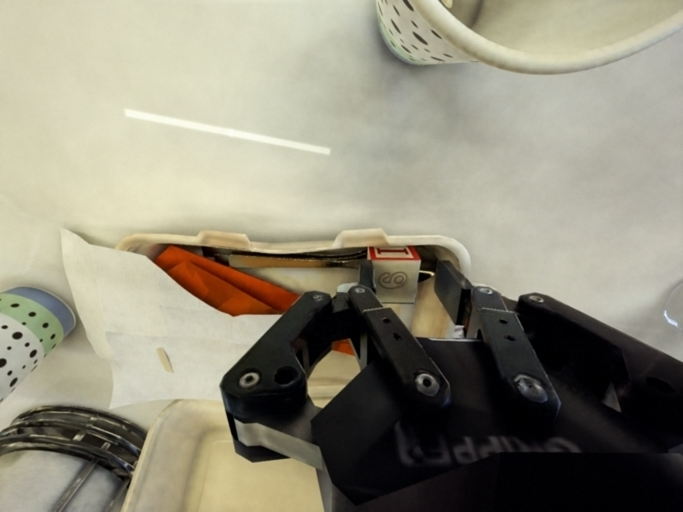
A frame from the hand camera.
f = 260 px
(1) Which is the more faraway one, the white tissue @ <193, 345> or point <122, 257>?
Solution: It would be the white tissue @ <193, 345>.
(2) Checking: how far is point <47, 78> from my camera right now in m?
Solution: Depth: 0.151 m.
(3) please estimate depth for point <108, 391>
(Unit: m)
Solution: Estimated at 0.277 m.
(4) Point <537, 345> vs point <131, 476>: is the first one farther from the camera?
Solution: No.
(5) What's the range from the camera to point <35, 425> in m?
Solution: Its depth is about 0.269 m.
